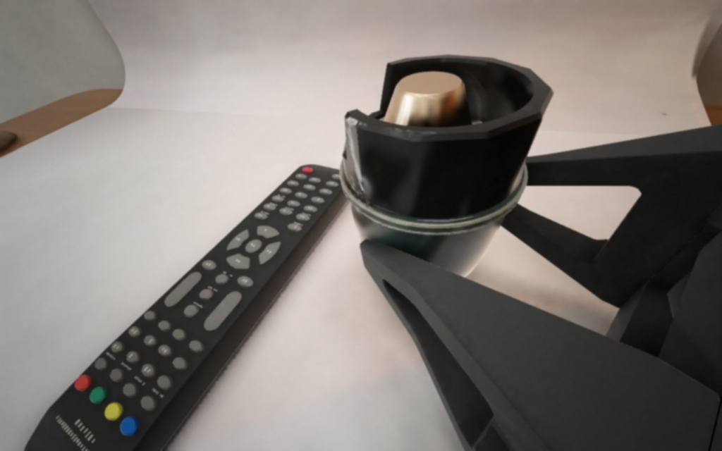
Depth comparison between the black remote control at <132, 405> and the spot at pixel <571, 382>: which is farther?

The black remote control at <132, 405>.

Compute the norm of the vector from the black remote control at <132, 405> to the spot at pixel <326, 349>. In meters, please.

0.076 m.

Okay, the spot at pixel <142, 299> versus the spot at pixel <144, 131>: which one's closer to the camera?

The spot at pixel <142, 299>.

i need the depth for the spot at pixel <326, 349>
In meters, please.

0.125 m.

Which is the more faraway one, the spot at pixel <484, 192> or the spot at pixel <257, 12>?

The spot at pixel <257, 12>.

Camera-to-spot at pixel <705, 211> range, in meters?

0.070 m.

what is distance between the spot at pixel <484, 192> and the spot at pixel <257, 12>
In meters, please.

0.371 m.

